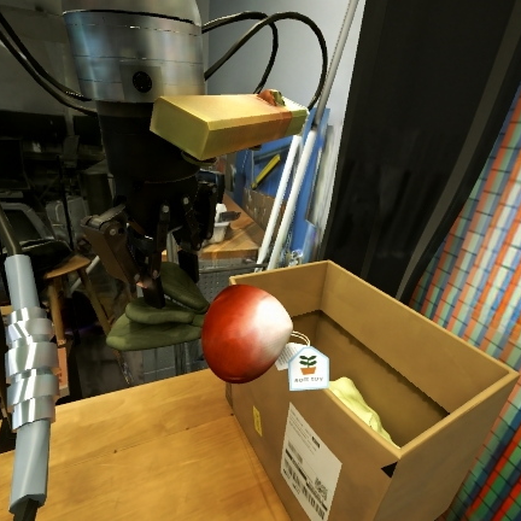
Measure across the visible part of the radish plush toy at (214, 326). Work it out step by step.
Actual span: about 19.3 cm
Edge pixels: (131, 302), (329, 360)
Span in pixels = sqrt((329 - 131)^2 + (360 - 302)^2) = 206 px
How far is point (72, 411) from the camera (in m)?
0.661
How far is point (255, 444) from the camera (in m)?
0.597
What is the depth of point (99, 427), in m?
0.635
